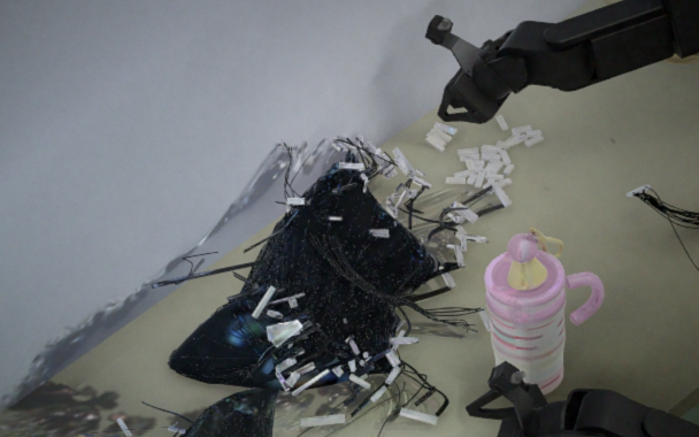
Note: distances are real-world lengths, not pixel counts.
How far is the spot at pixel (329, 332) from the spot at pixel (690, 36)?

0.58 meters

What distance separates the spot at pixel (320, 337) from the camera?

3.49 meters

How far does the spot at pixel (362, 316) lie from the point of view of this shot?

3.53 meters

